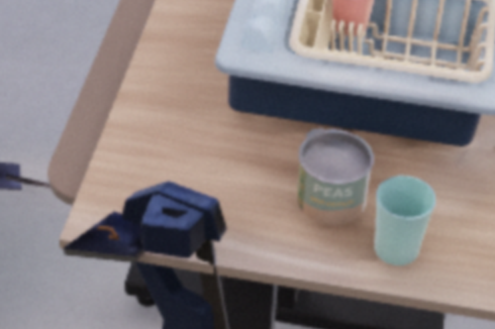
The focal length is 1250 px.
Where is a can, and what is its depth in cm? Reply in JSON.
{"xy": [329, 199], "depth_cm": 109.6}
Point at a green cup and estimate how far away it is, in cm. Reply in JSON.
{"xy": [396, 242], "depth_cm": 106.3}
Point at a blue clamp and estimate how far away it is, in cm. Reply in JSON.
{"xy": [185, 314], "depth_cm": 113.5}
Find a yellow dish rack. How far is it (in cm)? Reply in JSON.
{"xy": [313, 40], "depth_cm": 121.3}
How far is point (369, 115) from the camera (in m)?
1.18
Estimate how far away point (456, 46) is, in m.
1.24
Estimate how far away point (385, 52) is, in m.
1.23
